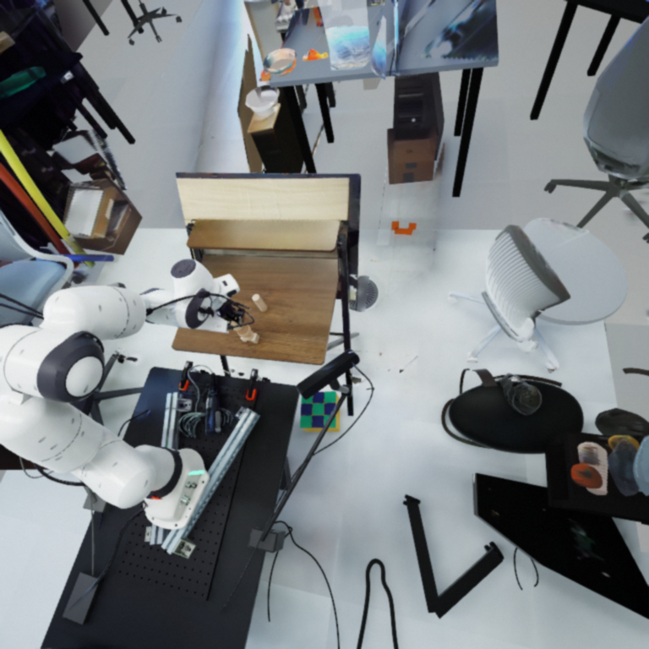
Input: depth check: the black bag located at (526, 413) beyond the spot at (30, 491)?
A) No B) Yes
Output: A)
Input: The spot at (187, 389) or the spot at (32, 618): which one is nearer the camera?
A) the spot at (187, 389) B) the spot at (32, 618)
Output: A)
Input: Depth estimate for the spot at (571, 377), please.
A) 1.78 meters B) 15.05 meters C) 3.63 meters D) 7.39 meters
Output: A)
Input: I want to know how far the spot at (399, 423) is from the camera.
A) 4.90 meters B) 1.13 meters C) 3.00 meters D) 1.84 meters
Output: D)
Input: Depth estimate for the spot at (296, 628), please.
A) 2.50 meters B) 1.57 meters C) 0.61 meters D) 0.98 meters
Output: B)
